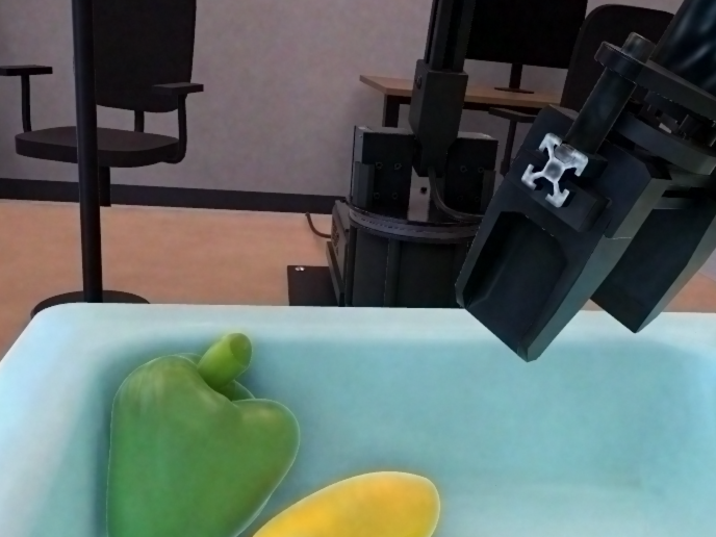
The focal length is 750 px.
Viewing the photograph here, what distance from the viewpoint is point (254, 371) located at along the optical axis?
0.238 meters

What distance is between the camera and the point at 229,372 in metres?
0.210

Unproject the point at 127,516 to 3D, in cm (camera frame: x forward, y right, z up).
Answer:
(19.4, -5.8, -6.3)

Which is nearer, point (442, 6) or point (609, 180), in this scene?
point (609, 180)

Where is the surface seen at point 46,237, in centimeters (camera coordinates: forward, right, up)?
(69.9, -27.9, 2.7)

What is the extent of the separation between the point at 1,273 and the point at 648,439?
51.1 centimetres

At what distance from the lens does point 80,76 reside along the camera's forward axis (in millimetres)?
468

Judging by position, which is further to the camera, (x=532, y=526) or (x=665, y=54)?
(x=532, y=526)

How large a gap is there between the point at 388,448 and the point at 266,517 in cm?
4.5

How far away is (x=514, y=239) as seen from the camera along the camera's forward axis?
157 millimetres

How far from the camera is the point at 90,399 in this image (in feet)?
0.655

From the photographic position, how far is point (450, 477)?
0.837 ft

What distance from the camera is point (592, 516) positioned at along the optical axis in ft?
0.805

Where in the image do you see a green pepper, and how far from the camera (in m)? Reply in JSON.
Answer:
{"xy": [212, 434], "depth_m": 0.193}

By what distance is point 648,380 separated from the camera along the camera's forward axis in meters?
0.260

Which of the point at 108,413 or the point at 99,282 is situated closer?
the point at 108,413

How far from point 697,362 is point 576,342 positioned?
45 mm

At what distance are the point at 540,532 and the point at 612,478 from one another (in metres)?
0.044
